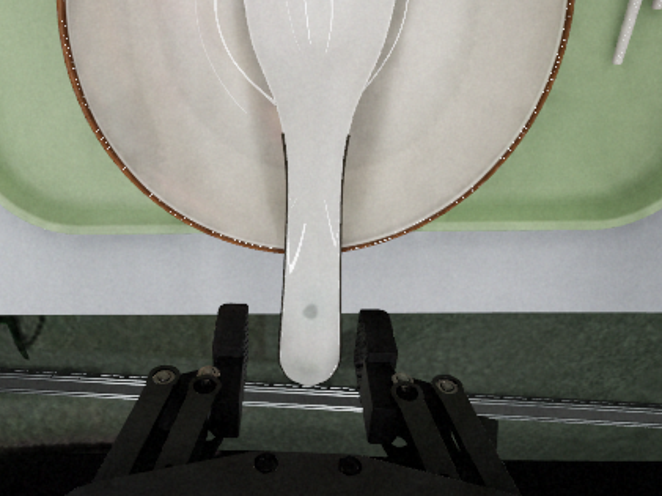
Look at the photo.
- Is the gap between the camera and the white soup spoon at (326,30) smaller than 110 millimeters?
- No.
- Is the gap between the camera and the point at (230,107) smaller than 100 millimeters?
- No.
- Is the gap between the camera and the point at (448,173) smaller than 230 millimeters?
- Yes.
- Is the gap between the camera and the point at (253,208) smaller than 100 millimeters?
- No.
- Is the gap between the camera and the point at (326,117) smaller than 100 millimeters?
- No.
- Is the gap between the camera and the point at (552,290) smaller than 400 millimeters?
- Yes.
